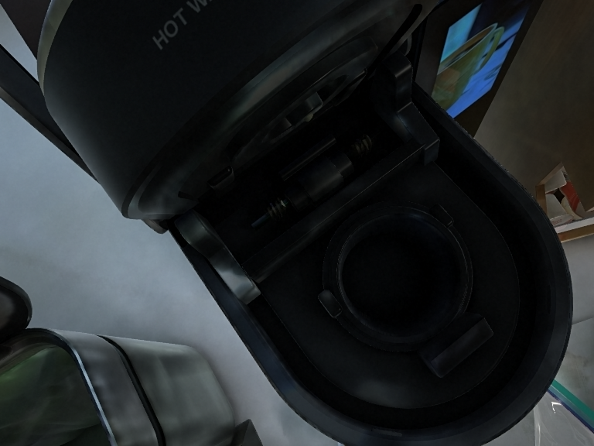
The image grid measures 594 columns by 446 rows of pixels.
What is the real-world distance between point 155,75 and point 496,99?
1.318ft

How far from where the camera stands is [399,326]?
182 mm

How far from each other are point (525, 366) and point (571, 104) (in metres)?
0.221

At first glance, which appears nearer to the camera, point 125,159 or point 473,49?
point 125,159

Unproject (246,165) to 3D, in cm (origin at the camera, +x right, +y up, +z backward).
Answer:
(-2.0, 2.3, -17.6)

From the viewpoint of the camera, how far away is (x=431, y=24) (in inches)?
6.31

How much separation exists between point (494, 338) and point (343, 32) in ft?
0.422

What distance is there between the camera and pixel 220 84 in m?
0.072

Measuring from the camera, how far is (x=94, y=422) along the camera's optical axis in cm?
43.1

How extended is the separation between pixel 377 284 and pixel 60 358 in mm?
222

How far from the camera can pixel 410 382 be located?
0.161 m

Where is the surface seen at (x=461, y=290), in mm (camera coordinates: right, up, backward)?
(60, -25, -164)

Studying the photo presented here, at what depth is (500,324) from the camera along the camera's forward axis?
0.535 ft

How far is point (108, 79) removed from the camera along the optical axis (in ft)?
0.259

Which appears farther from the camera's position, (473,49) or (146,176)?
(473,49)

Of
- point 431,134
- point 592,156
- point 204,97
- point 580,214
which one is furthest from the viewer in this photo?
point 580,214

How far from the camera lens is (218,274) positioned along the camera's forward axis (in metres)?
0.174

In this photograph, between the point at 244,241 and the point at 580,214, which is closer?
the point at 244,241

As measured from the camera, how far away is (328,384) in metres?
0.169

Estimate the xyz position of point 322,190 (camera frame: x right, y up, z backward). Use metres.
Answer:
(0.010, 0.012, -0.174)

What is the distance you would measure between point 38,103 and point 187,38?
75 mm

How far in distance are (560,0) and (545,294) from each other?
8.74 inches

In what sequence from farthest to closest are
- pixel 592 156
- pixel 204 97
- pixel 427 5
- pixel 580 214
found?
pixel 580 214, pixel 592 156, pixel 427 5, pixel 204 97
